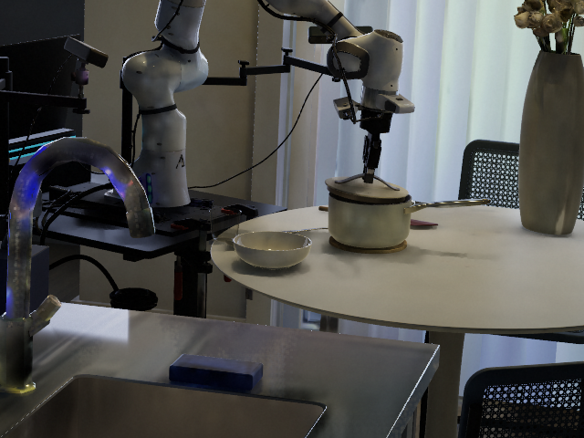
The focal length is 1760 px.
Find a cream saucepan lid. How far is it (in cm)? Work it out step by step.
Pixel: (374, 192)
Edges: (325, 181), (407, 195)
Size in the image = sqrt((407 - 325)**2 + (195 - 181)**2) = 83 px
True size ~ 20.0 cm
Depth = focal length * true size / size in the image = 1760 * 20.0 / 83 = 424.1 cm
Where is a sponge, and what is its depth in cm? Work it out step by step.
Pixel: (197, 370)
Edges: (169, 366), (261, 377)
Size in the image = sqrt((261 - 169)**2 + (377 - 366)**2) = 93 px
True size ~ 13.8 cm
Depth = focal length * true size / size in the image = 1760 * 13.8 / 93 = 261.2 cm
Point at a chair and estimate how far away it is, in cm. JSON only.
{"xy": [474, 383], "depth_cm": 307.4}
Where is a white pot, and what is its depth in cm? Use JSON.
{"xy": [373, 225], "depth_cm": 412.2}
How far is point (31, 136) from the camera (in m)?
4.71
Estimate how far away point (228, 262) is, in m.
4.03
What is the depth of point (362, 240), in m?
4.13
